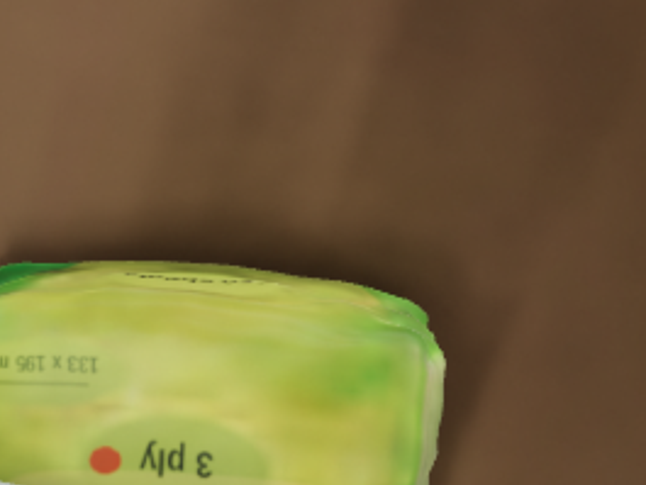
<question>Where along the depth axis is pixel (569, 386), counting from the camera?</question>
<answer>13.2 in, roughly.</answer>
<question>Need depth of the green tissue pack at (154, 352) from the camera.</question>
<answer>10.8 in from the camera.</answer>
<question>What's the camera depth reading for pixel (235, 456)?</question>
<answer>11.0 in from the camera.</answer>
